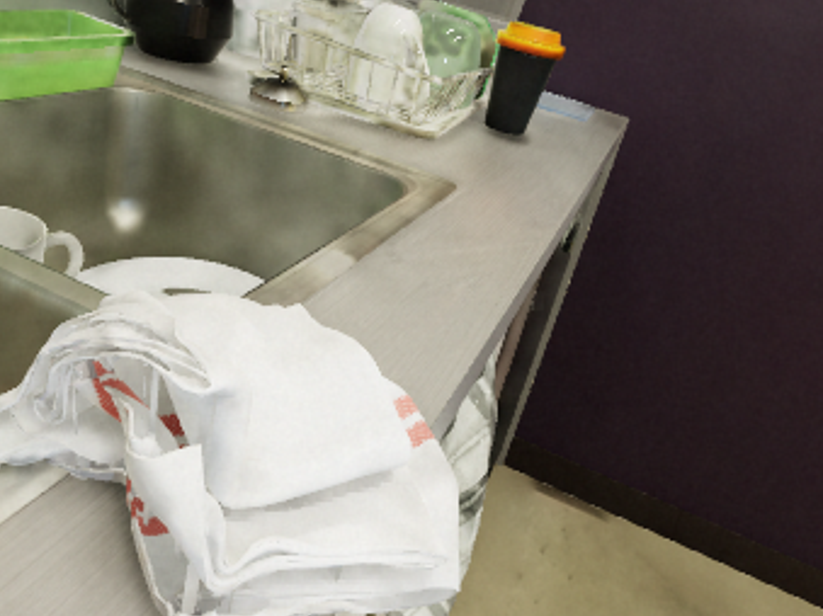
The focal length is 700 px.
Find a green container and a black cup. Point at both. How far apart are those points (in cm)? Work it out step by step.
Green container: pixel (35, 56), depth ≈ 66.7 cm
Black cup: pixel (535, 59), depth ≈ 98.9 cm
Gap in the image plane ≈ 53.7 cm
Depth gap = 98.9 - 66.7 = 32.2 cm
Straight-line distance = √(gap in the image plane² + depth gap²) = √(53.7² + 32.2²) = 62.6 cm
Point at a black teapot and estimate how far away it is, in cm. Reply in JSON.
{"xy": [195, 20], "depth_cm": 92.4}
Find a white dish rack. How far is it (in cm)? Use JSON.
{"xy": [372, 107], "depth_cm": 92.4}
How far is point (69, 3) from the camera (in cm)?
86.7
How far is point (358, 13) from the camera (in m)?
1.053
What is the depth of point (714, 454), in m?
1.603
